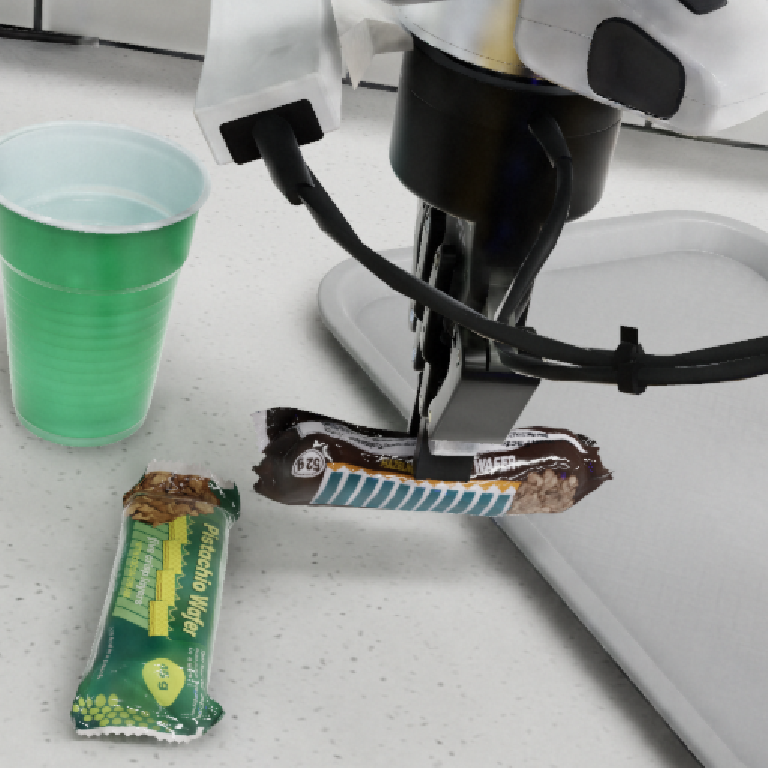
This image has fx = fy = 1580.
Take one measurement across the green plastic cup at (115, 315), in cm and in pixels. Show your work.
Real span ≈ 13.5 cm
Endpoints: (85, 120), (134, 431)
Span in the image = √((134 - 85)² + (431 - 120)²) = 315 px
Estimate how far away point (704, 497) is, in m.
0.732
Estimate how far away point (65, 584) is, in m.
0.614
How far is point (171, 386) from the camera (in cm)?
73.3
